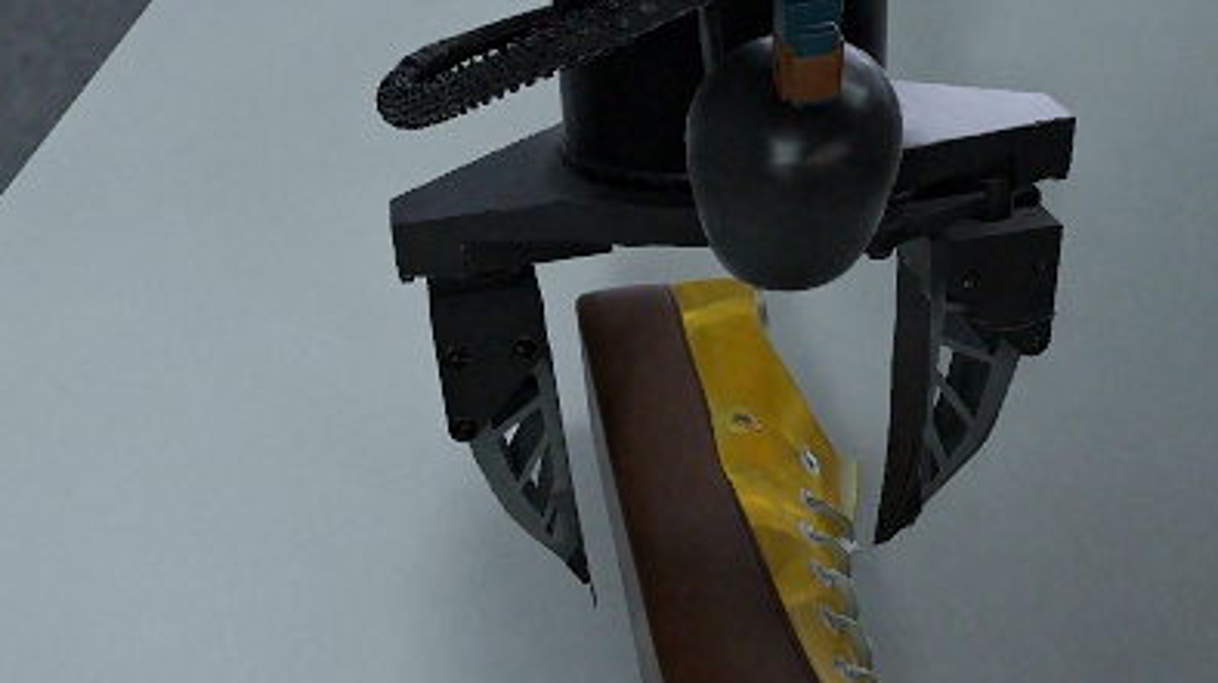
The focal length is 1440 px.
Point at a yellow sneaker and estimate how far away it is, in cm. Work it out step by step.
Pixel: (752, 560)
Edge pixels: (637, 659), (859, 614)
Size in the image = sqrt((859 - 637)^2 + (659 - 614)^2) = 227 px
True size ≈ 6.0 cm
Distance = focal length * true size / size in the image = 1440 * 6.0 / 227 = 38.1 cm
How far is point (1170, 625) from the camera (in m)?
0.418
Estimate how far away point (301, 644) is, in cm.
46.3
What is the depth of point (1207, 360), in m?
0.469
